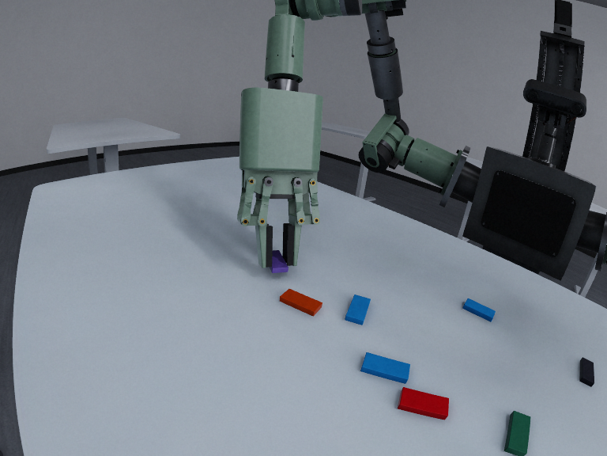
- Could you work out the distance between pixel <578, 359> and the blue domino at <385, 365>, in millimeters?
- 281 millimetres.
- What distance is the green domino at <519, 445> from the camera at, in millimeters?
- 161 millimetres.
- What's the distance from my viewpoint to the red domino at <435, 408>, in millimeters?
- 206 millimetres.
